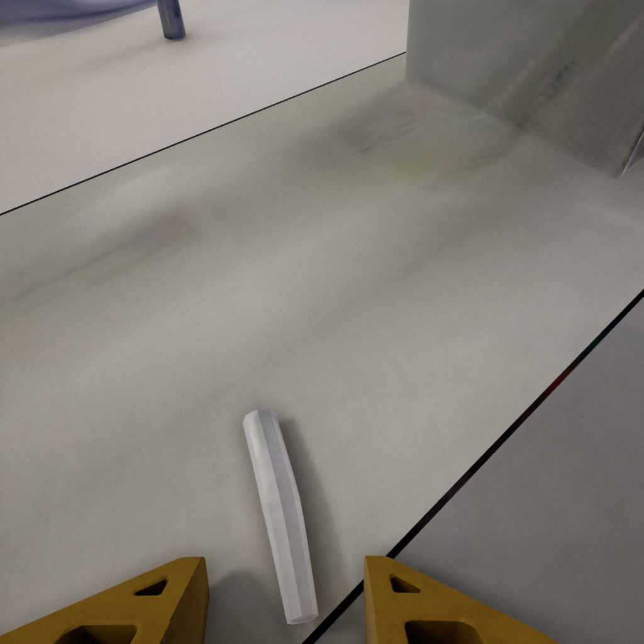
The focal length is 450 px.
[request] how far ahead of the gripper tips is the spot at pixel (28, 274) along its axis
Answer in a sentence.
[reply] The axial distance from the jaws to the spot at pixel (28, 274) is 0.078 meters.
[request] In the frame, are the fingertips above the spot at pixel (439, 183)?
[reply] No.
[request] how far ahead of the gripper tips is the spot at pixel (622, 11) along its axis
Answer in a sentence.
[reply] The axial distance from the jaws to the spot at pixel (622, 11) is 0.109 meters.
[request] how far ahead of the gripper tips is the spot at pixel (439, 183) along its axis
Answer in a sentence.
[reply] The axial distance from the jaws to the spot at pixel (439, 183) is 0.123 meters.
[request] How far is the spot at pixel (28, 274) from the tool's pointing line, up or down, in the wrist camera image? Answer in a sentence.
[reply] In the eye-in-hand camera, the up/down gap between the gripper's aim and the spot at pixel (28, 274) is 0.040 meters up.
